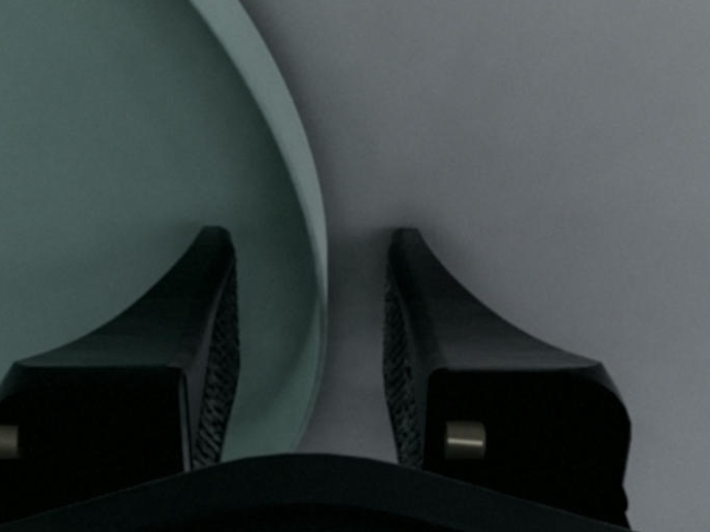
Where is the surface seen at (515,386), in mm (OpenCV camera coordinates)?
(19, 14, 136)

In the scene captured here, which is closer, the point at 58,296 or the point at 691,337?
the point at 691,337

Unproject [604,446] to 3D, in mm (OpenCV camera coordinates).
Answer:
(30, 22, 141)

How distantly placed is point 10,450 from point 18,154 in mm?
97

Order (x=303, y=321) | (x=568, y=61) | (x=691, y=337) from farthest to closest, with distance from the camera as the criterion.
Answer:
1. (x=303, y=321)
2. (x=691, y=337)
3. (x=568, y=61)

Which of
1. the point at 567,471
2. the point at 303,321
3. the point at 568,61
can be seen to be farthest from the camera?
the point at 303,321

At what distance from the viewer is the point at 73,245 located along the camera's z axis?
8.96 inches

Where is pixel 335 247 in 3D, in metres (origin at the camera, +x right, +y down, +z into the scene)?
(-0.004, -0.003, 0.211)

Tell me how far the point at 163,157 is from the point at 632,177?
0.083 meters

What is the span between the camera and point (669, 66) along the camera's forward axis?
0.171 meters

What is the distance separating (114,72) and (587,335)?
0.315 ft

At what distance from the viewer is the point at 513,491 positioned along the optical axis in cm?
14.4

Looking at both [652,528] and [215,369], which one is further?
[652,528]

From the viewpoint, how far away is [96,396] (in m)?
0.132

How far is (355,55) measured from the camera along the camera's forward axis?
0.185 m

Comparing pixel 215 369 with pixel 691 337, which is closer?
pixel 215 369

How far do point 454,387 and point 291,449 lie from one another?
0.085 m

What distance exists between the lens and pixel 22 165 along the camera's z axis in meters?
0.218

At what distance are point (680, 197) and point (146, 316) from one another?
8.6 centimetres

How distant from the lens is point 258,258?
215 mm

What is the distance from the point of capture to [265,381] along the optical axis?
23.5 cm

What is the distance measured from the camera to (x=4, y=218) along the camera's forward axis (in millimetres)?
229

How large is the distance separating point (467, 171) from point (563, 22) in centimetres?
3.2
